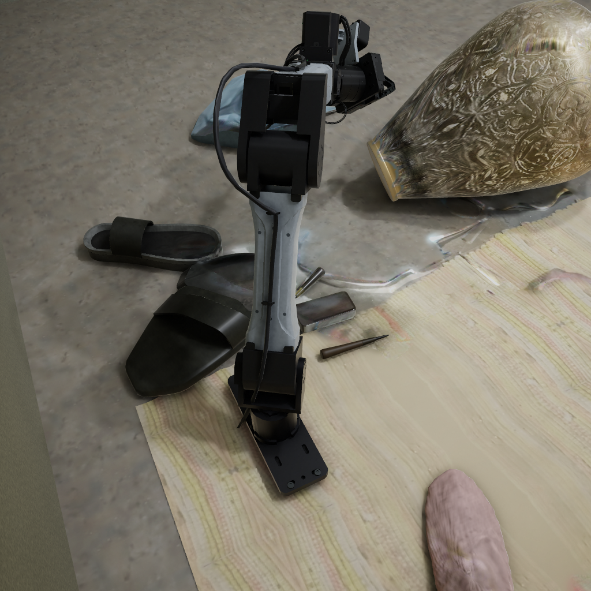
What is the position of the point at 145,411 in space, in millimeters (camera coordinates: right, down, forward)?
(-219, 170, 888)

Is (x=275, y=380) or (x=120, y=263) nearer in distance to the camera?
(x=275, y=380)

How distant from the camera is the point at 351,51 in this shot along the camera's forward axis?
0.991 metres

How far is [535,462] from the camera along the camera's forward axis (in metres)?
0.817

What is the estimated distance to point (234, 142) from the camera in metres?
1.296

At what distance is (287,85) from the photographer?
2.265 feet

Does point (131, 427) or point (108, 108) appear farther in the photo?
point (108, 108)

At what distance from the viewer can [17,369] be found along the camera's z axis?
2.791 feet

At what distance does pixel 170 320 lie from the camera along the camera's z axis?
0.973m

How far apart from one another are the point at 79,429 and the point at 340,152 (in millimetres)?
763

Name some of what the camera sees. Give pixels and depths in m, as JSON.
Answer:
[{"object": "dark sharpening stone", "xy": [314, 310], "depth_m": 0.981}, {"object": "dark slipper", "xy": [223, 315], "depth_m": 0.930}]

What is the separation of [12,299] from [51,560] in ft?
1.659

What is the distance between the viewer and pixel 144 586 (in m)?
0.731

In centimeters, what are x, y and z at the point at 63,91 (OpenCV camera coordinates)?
(-56.9, -50.0, 149.2)

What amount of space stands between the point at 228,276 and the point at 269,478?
36.8cm

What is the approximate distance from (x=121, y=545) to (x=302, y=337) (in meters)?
0.346

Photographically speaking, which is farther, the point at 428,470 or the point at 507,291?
the point at 507,291

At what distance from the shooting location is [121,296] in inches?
40.95
